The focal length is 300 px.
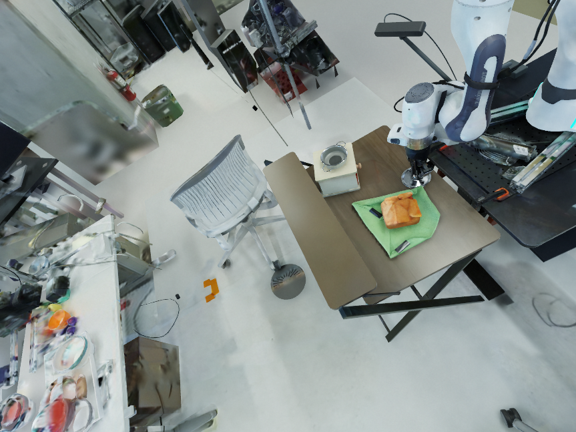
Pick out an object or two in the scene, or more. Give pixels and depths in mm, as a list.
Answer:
- light grey chair [231, 179]: 1408 mm
- silver pot [337, 158]: 1100 mm
- orange block [396, 205]: 967 mm

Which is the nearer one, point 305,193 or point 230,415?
point 305,193

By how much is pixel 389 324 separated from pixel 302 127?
1696 millimetres

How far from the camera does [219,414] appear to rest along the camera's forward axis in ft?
5.06

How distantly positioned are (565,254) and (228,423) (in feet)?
6.07

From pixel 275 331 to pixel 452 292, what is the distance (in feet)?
3.12

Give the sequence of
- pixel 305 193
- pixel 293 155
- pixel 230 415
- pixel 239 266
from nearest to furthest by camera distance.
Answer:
1. pixel 305 193
2. pixel 293 155
3. pixel 230 415
4. pixel 239 266

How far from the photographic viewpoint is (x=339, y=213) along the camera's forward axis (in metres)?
1.11

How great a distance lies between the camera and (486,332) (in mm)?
1353

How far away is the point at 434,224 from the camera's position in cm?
96.3

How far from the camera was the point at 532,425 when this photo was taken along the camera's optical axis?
115.1cm

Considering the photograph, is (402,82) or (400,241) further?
(402,82)

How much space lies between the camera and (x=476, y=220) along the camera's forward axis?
0.93 metres

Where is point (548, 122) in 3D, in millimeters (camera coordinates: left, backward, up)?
(-790, -911, 282)

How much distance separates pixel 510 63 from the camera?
114.9 cm

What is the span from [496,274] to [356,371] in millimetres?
840

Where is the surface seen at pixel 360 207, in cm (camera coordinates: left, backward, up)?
(-26.3, -107.2, 2.8)

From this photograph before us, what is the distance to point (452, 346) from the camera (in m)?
1.37
